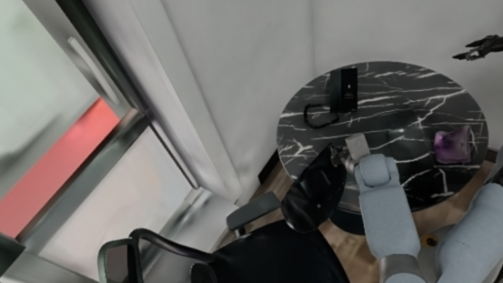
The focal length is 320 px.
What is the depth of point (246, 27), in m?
1.45
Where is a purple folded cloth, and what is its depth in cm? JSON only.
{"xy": [453, 146], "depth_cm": 122.1}
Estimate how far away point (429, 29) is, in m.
1.54
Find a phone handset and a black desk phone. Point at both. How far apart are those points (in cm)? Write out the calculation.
Phone handset: pixel (333, 94), depth: about 146.7 cm
Black desk phone: pixel (348, 78), depth: about 145.3 cm
Difference across the image: about 9.2 cm
Depth difference = 146.7 - 145.3 = 1.4 cm
Total distance = sqrt(difference across the image^2 + depth difference^2) = sqrt(9.2^2 + 1.4^2) = 9.3 cm
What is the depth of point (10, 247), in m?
1.26
